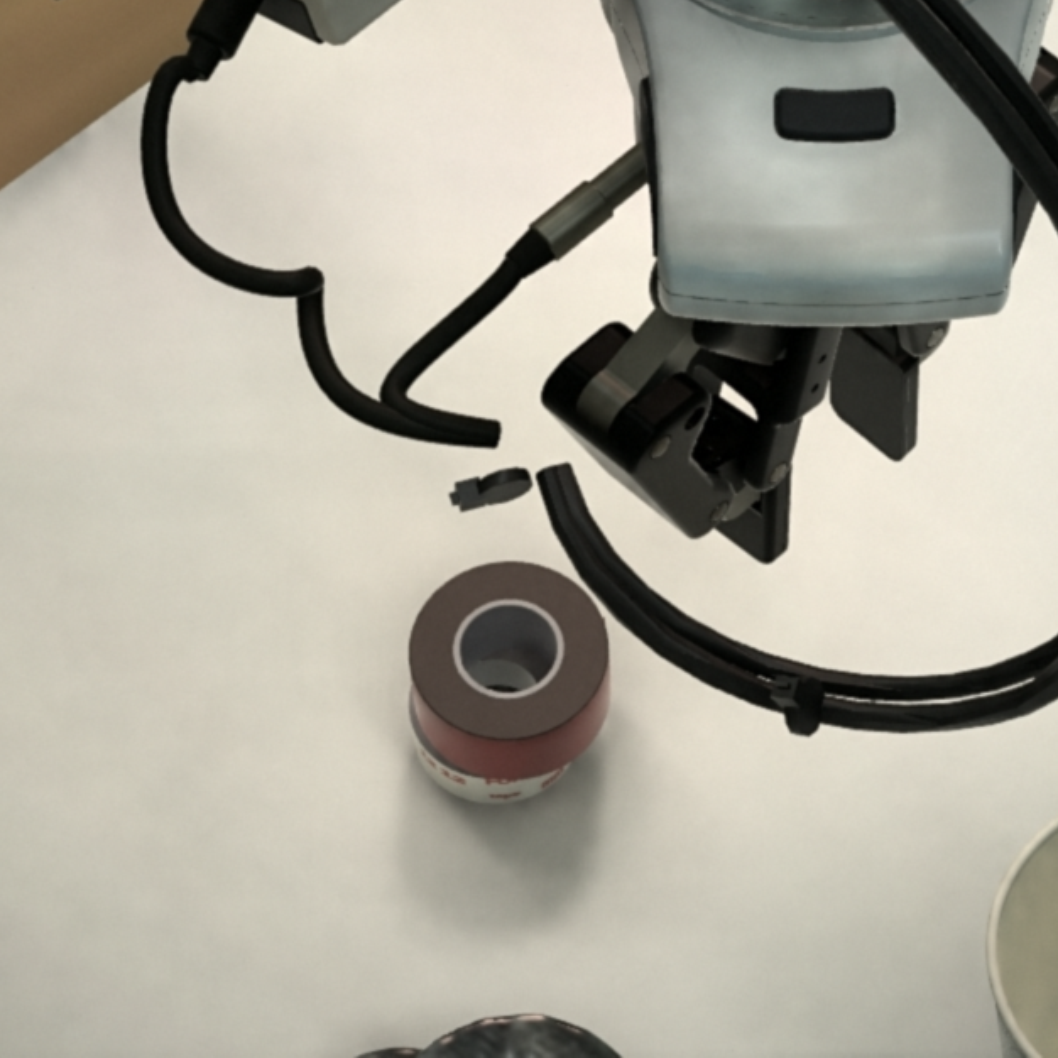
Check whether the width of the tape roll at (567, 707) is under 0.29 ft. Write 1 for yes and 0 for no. 1
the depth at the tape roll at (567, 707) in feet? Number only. 4.0
